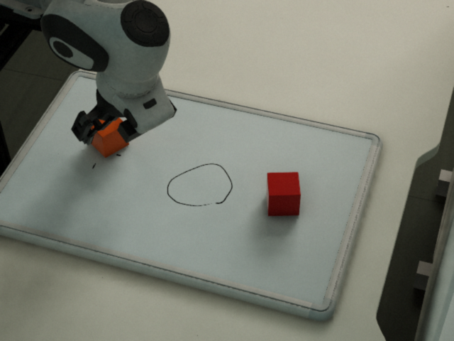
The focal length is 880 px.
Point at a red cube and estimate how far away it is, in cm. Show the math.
Location: (281, 201)
Opposite edges: (283, 172), (283, 215)
Apparent size = 215 − 172 = 43 px
True size ≈ 6.9 cm
Depth = focal length × true size / apparent size = 880 × 6.9 / 43 = 141.2 cm
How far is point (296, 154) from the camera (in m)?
1.50
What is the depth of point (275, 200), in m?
1.38
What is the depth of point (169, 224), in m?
1.40
